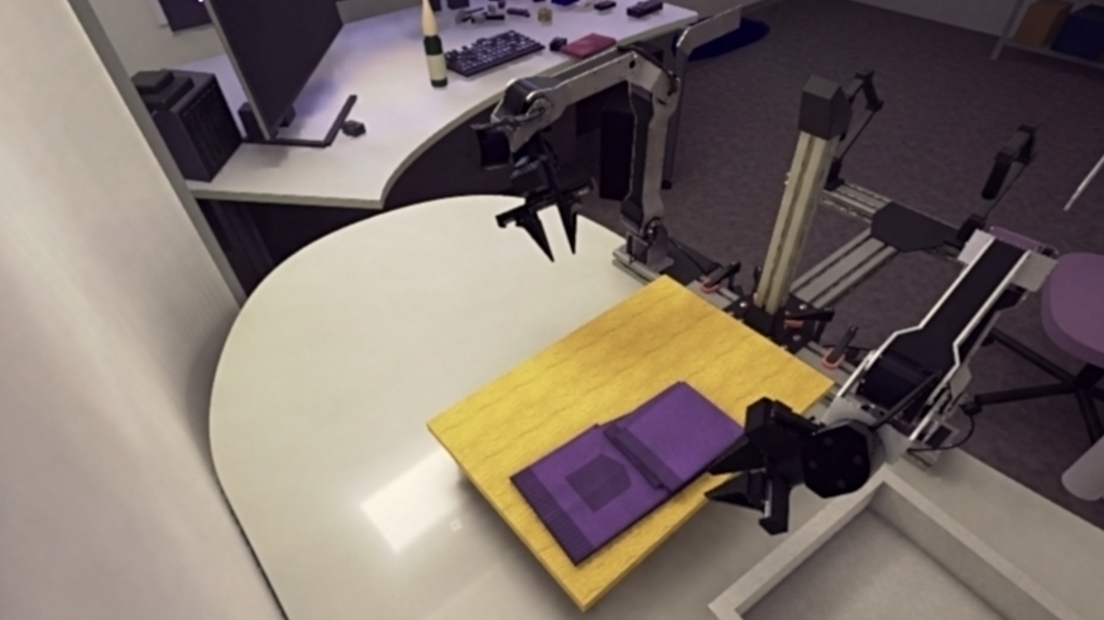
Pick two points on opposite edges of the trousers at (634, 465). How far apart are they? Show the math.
Real size ≈ 14.7 cm
Edge pixels: (605, 423), (662, 504)
Apparent size = √((662 − 605)² + (504 − 423)²) = 99 px
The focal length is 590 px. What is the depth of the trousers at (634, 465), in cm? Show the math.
Distance = focal length × real size / apparent size = 590 × 14.7 / 99 = 87.6 cm
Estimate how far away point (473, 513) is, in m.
0.902
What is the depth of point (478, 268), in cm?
132.1
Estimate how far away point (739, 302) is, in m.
1.151
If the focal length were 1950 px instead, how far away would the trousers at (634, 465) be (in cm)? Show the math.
Distance = focal length × real size / apparent size = 1950 × 14.7 / 99 = 289.5 cm
